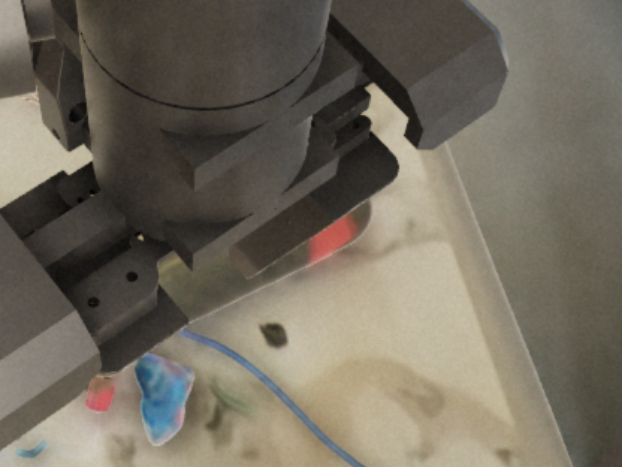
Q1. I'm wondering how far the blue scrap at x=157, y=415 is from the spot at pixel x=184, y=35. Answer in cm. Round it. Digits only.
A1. 27

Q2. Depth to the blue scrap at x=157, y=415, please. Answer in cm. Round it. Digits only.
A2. 50

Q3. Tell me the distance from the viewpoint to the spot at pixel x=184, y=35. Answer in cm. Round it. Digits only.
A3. 25

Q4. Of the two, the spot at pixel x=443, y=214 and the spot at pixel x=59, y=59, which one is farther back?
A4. spot at pixel x=443, y=214

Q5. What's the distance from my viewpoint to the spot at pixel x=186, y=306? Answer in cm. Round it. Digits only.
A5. 51

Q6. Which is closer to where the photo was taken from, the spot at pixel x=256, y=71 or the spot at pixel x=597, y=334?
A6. spot at pixel x=256, y=71

